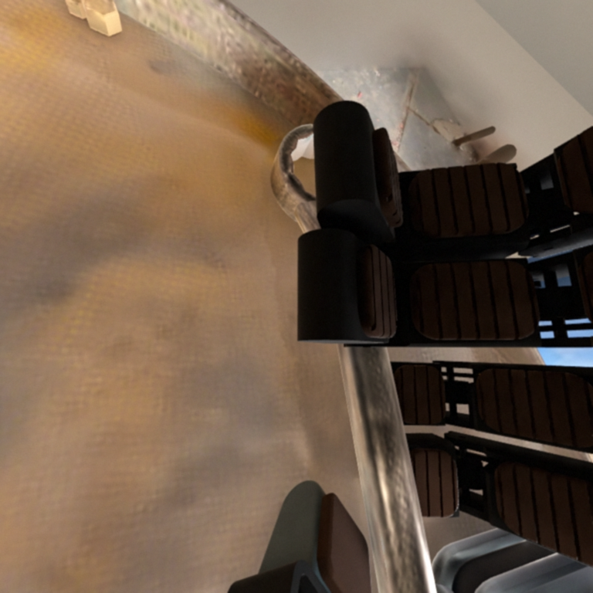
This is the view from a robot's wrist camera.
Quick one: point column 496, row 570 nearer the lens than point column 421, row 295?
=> no
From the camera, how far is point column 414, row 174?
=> 0.068 meters, roughly.
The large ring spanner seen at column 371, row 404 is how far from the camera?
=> About 0.073 meters from the camera.
